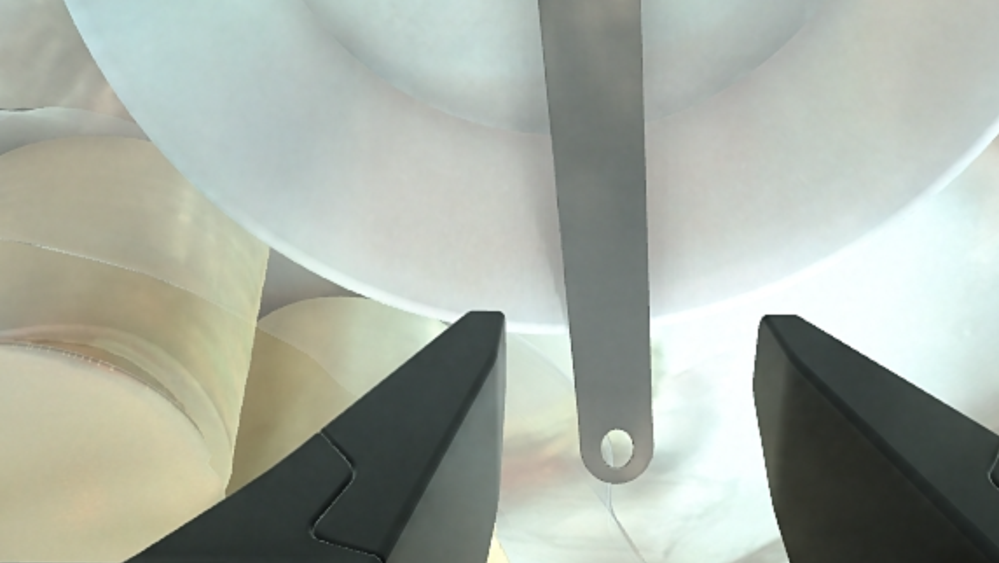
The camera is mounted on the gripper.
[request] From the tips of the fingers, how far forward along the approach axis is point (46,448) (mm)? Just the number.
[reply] 51
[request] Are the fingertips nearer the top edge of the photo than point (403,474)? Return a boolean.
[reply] True
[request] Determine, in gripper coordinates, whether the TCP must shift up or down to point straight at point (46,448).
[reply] down
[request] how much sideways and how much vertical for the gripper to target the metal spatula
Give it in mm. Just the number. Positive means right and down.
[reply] -3, -13
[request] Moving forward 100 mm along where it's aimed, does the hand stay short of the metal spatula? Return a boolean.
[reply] False
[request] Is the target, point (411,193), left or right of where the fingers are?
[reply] left
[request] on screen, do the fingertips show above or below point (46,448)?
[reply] Above
